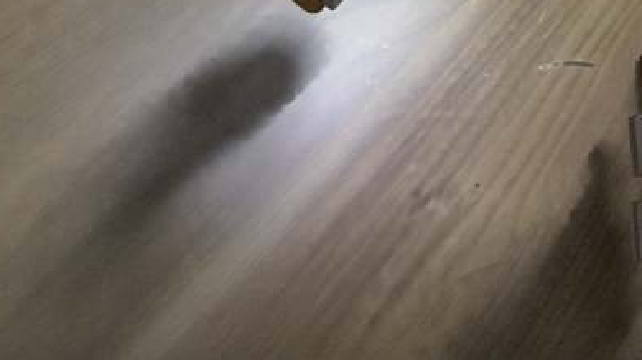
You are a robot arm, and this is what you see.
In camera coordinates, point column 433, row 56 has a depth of 6.8 in.
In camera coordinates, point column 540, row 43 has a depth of 7.3 in.
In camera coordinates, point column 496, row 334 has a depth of 6.4 in.
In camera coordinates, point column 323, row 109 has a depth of 6.3 in.
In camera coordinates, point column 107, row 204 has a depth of 5.5 in.
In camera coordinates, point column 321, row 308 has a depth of 5.8 in.
